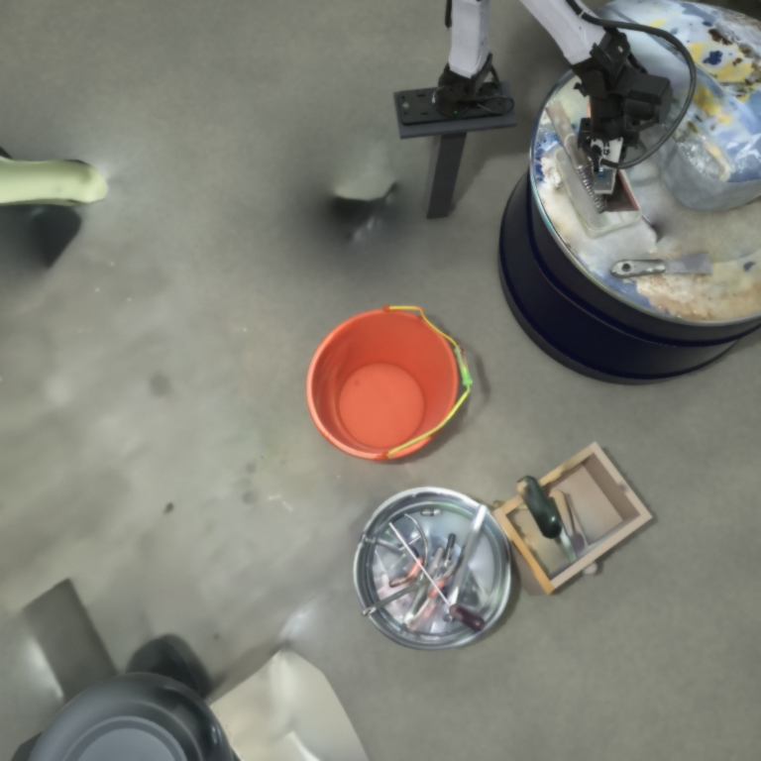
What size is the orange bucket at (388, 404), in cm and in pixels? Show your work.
Physical span ≈ 31.9 cm
Opposite edges: (329, 441), (435, 326)
Span in the image = √((435 - 329)² + (441 - 326)²) = 156 px
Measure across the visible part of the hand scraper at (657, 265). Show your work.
Physical span ≈ 19.0 cm
Opposite edges: (609, 269), (710, 262)
Span in the image = √((710 - 609)² + (269 - 262)²) = 101 px
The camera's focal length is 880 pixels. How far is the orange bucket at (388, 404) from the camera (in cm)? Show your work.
Depth = focal length × physical span / span in the image = 880 × 31.9 / 156 = 179.9 cm
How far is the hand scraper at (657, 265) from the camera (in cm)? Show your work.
Depth = focal length × physical span / span in the image = 880 × 19.0 / 101 = 165.5 cm
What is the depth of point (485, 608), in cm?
171.2
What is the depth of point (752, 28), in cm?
161.2
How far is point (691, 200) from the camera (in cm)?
158.4
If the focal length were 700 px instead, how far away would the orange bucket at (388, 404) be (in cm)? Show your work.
Depth = focal length × physical span / span in the image = 700 × 31.9 / 156 = 143.1 cm
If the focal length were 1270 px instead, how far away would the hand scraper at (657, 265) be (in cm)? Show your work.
Depth = focal length × physical span / span in the image = 1270 × 19.0 / 101 = 238.9 cm
